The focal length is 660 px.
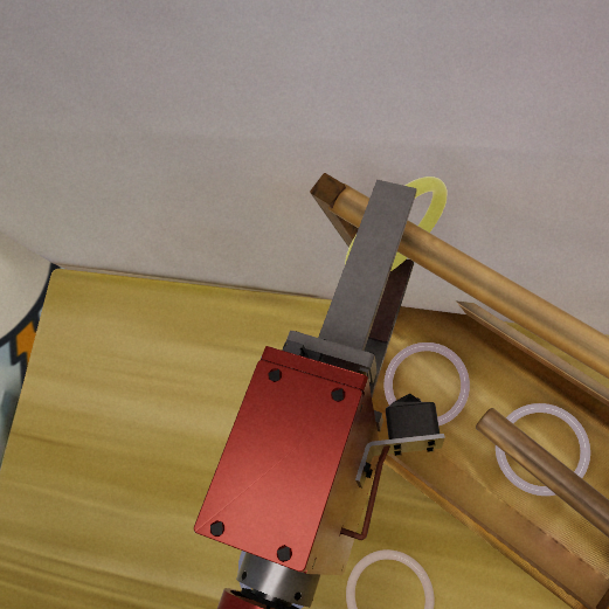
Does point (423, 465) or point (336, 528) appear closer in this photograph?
point (336, 528)

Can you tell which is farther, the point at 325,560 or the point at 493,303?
the point at 493,303

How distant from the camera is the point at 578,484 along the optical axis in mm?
385

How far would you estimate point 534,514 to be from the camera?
1.688 feet

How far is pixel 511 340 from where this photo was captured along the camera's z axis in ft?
1.757

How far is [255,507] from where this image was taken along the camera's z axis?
0.765 feet

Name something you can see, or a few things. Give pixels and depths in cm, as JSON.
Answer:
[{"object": "pale lilac bracelet", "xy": [586, 454], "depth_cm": 50.6}, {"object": "brown wooden jewelry stand", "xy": [581, 541], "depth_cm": 50.1}, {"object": "yellow bracelet", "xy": [429, 219], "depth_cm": 37.6}]

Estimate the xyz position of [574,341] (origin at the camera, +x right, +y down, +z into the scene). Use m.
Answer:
(0.130, 0.018, 0.313)

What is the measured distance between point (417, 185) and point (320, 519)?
0.176m

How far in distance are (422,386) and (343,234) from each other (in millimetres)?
197

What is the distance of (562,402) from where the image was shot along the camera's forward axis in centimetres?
52.7

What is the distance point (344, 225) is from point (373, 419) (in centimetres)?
13.4

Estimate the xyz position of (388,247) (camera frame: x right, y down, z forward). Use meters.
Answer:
(0.040, -0.027, 0.308)

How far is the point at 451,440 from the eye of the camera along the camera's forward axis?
1.787 feet

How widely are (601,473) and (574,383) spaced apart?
7.2cm

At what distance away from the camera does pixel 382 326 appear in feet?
1.235

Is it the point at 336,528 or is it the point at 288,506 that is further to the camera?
the point at 336,528

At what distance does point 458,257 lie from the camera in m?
0.337
